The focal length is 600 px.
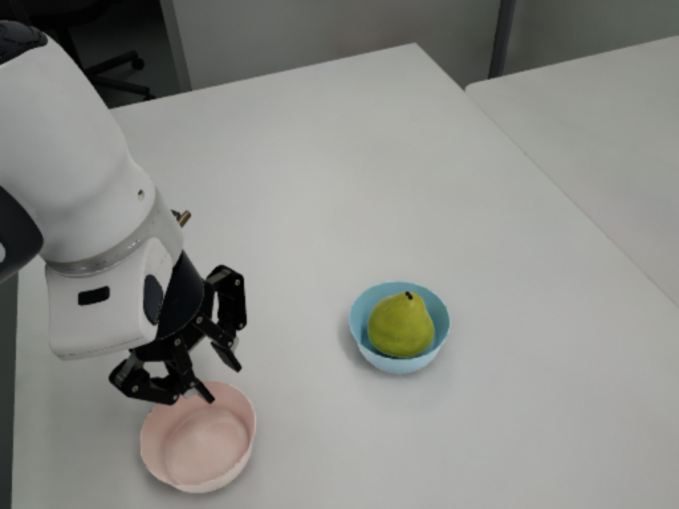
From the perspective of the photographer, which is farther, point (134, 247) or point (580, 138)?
point (580, 138)

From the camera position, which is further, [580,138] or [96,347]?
[580,138]

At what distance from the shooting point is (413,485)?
613 millimetres

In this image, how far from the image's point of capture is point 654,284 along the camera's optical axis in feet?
2.574

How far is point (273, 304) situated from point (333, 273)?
0.307ft

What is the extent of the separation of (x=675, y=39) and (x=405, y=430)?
42.16 inches

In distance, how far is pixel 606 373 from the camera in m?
0.695

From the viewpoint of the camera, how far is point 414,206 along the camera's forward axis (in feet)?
3.000

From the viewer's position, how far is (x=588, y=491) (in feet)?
1.972

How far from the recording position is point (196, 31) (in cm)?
161.2

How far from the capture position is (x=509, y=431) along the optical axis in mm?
650

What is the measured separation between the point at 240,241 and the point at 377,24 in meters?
1.129

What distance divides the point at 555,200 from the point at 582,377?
31.3 cm

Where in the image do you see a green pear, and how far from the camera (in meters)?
[406,333], 0.681 meters

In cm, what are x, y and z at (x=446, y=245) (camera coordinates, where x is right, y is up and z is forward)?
(15.1, 1.2, 85.2)

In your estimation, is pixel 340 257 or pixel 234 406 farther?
pixel 340 257

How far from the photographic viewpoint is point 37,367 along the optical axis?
29.02 inches

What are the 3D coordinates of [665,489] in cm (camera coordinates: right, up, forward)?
(32.4, -23.4, 59.8)
